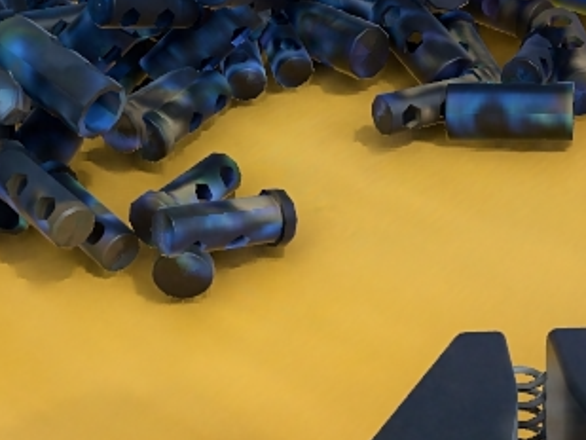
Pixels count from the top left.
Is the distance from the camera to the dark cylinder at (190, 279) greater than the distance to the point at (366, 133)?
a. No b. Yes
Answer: a. No
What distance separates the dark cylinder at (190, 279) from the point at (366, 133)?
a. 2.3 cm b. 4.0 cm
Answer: b. 4.0 cm
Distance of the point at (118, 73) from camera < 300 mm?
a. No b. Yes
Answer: b. Yes
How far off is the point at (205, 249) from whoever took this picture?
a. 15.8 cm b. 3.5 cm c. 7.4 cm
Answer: a. 15.8 cm
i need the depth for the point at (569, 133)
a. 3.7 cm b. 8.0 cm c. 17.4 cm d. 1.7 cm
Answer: c. 17.4 cm
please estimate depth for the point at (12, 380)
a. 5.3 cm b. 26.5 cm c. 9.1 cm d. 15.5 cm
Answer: d. 15.5 cm
